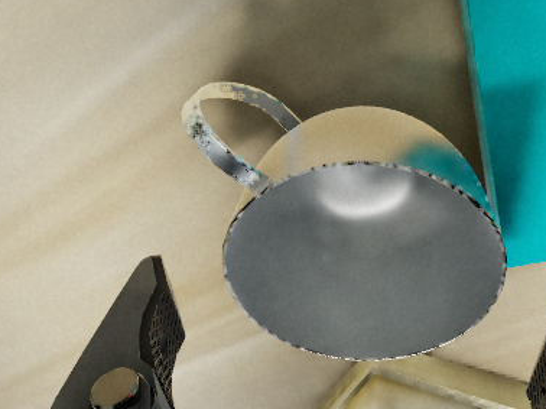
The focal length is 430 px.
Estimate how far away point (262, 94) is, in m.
0.13
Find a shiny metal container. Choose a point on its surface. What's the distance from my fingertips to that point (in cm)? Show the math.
Where the fingertips would meet: pixel (361, 245), depth: about 13.1 cm
Shiny metal container: pixel (415, 242), depth: about 17.1 cm
Ahead = object depth - fingertip depth = 17.1 - 13.1 = 4.0 cm
Right of the fingertips: about 2.4 cm
Down from the fingertips: about 0.5 cm
Total distance = sqrt(ahead^2 + right^2 + down^2) = sqrt(4.0^2 + 2.4^2 + 0.5^2) = 4.7 cm
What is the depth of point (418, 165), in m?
0.10
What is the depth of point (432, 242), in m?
0.17
